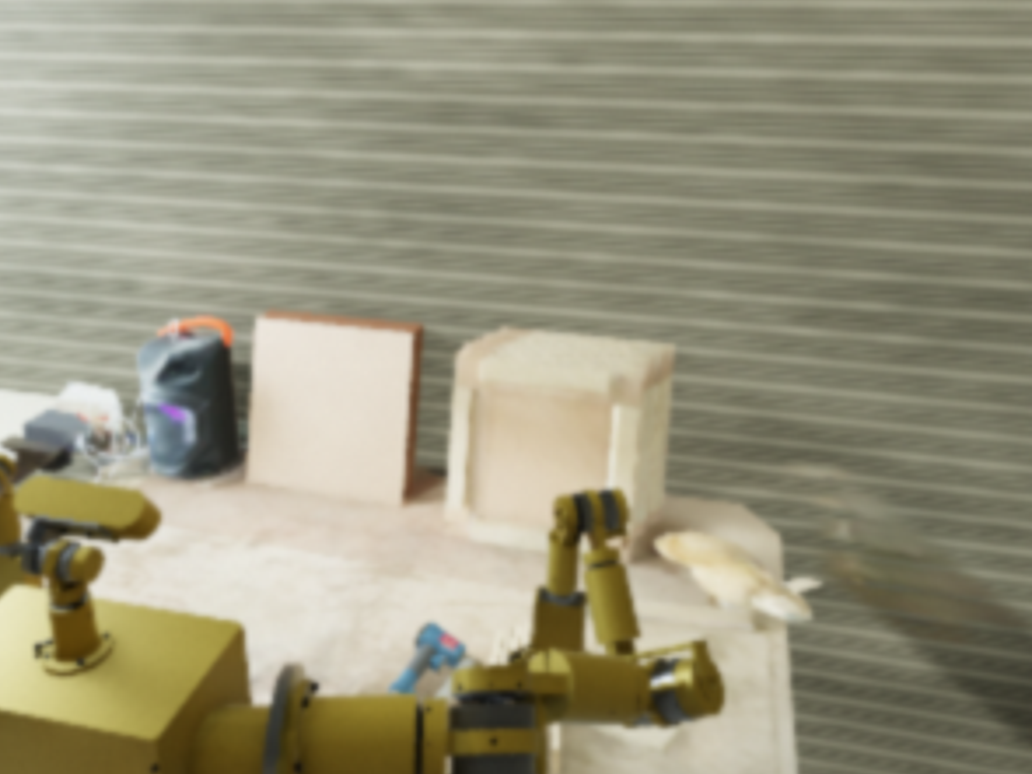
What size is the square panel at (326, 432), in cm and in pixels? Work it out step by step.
Actual size ≈ 44.9 cm
Endpoints: (321, 493), (337, 326)
Size in the image = √((337 − 321)² + (493 − 326)²) = 168 px
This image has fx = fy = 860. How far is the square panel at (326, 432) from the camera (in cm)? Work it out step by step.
Distance from the camera = focal length × actual size ÷ size in the image = 860 × 44.9 ÷ 168 = 229.8 cm
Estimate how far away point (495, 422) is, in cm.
207.3
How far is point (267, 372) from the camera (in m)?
2.315
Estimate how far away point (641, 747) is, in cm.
151.3
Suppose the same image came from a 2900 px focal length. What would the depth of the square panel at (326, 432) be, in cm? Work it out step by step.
Distance from the camera = focal length × actual size ÷ size in the image = 2900 × 44.9 ÷ 168 = 775.1 cm
